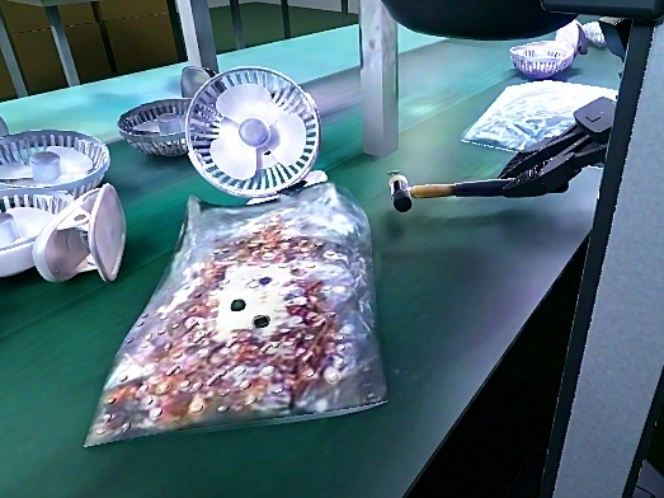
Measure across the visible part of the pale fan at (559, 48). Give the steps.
Real size ≈ 19.2 cm
Endpoints: (516, 68), (586, 37)
Size in pixels = sqrt((586 - 516)^2 + (68 - 37)^2) = 77 px
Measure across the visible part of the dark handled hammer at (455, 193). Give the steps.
Real size ≈ 14.1 cm
Endpoints: (391, 193), (501, 193)
Size in pixels = 501 - 391 = 110 px
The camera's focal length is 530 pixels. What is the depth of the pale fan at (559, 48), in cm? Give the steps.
Distance from the camera = focal length * real size / size in pixels = 530 * 19.2 / 77 = 132.2 cm
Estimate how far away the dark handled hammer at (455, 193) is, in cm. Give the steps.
Distance from the camera = focal length * real size / size in pixels = 530 * 14.1 / 110 = 67.9 cm
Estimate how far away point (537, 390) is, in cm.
103.7
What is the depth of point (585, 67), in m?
1.388
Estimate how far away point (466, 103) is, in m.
1.107
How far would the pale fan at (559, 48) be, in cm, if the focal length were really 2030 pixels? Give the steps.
Distance from the camera = focal length * real size / size in pixels = 2030 * 19.2 / 77 = 506.2 cm
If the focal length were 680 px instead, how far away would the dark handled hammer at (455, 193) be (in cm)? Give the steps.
Distance from the camera = focal length * real size / size in pixels = 680 * 14.1 / 110 = 87.2 cm
